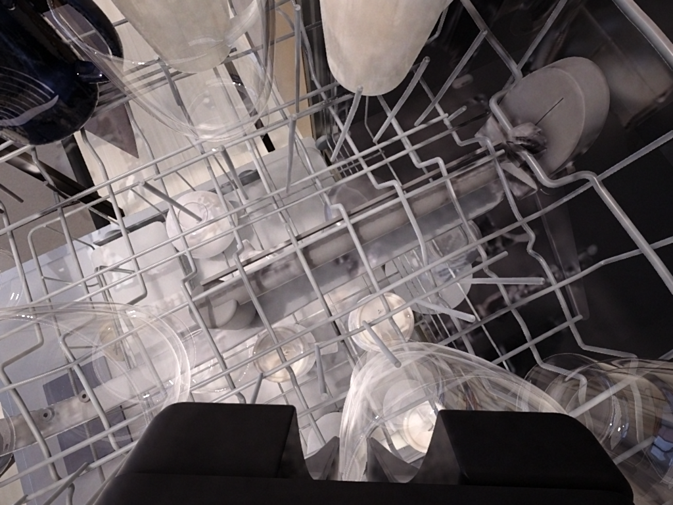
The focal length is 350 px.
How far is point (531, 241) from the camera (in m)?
0.247
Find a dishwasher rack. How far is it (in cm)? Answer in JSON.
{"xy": [538, 111], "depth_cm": 21.3}
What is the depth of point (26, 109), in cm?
22.9
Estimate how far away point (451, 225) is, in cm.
31.0
